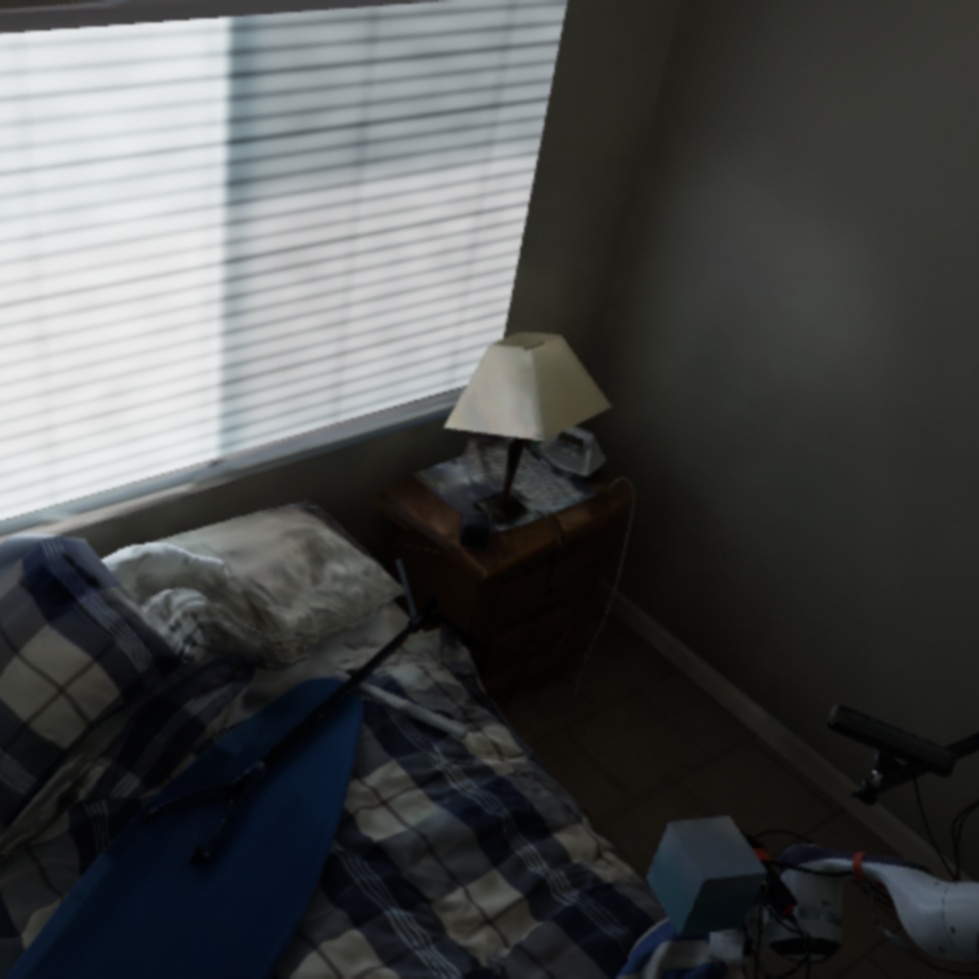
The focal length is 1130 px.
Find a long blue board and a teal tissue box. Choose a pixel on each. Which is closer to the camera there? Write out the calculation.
Long blue board: pixel (278, 841), depth ≈ 200.8 cm
Teal tissue box: pixel (696, 873), depth ≈ 167.3 cm
Comparison: 167.3 < 200.8
Closer: teal tissue box
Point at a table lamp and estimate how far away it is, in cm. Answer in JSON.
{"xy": [535, 398], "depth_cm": 262.7}
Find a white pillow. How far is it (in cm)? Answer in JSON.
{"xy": [284, 572], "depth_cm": 251.0}
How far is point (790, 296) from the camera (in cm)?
281.1
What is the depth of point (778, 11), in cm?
263.2
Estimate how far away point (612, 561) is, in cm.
361.9
